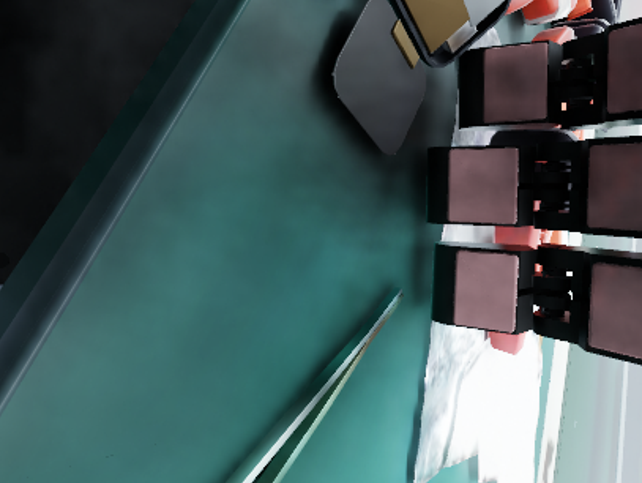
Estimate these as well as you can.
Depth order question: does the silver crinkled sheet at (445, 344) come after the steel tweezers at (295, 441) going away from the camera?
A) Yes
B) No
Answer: A) Yes
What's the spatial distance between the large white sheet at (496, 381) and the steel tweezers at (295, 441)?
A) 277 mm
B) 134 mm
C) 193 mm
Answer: B) 134 mm
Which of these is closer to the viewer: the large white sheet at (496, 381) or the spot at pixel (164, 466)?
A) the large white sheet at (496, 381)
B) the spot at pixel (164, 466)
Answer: B) the spot at pixel (164, 466)
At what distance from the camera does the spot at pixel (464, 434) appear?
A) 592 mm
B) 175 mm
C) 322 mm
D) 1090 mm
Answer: B) 175 mm
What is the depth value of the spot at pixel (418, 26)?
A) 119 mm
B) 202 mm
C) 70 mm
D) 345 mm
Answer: A) 119 mm
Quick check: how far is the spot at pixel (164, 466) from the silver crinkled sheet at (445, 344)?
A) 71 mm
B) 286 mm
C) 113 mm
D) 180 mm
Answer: C) 113 mm
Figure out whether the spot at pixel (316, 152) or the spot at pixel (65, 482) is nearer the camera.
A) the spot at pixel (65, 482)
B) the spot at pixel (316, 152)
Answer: A) the spot at pixel (65, 482)
